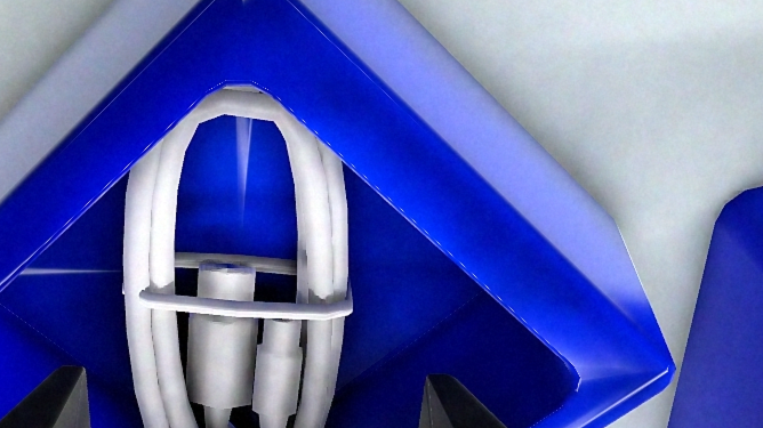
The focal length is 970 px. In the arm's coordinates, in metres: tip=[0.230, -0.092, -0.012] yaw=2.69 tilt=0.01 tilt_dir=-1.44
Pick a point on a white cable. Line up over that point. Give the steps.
White cable: pixel (289, 414)
Spot straight below the gripper: (257, 251)
Gap right in the image: about 0.006 m
Gap up in the image: about -0.024 m
Image right, in the arm's axes = (cos(yaw), sin(yaw)) = (cos(2.69), sin(2.69)) = (-0.900, 0.436)
Image up, in the arm's axes = (-sin(yaw), cos(yaw)) = (-0.436, -0.900)
Move = gap right * image right + gap up * image up = 0.006 * (-0.900, 0.436) + (-0.024) * (-0.436, -0.900) = (0.005, 0.024) m
New position = tip + move = (0.230, -0.092) + (0.005, 0.024) = (0.235, -0.068) m
Length of the move = sqrt(0.005^2 + 0.024^2) = 0.025 m
Lined up already (within 0.02 m)? 0.025 >= 0.02, so no
